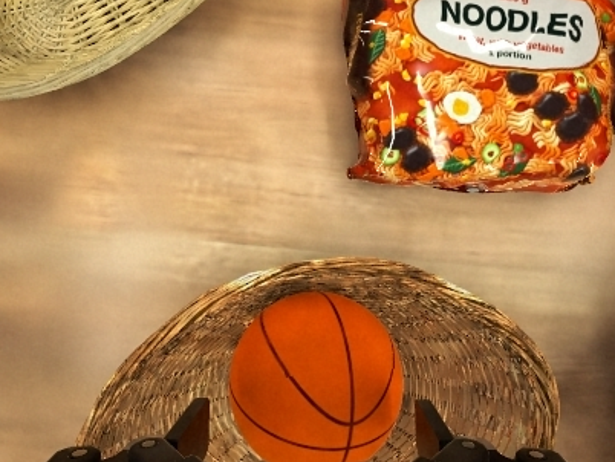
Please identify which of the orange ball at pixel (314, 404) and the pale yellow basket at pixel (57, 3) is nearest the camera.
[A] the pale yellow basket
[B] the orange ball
B
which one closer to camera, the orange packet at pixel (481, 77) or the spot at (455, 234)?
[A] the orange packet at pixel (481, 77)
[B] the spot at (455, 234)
A
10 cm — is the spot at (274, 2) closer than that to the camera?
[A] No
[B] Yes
A
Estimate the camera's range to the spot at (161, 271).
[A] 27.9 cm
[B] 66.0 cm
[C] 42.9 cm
A
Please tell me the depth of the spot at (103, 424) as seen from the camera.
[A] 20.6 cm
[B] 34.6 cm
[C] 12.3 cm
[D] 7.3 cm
A
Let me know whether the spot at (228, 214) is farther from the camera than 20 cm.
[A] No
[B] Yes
B
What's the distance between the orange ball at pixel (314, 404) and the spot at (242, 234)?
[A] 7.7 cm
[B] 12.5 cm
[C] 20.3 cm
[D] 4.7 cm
B
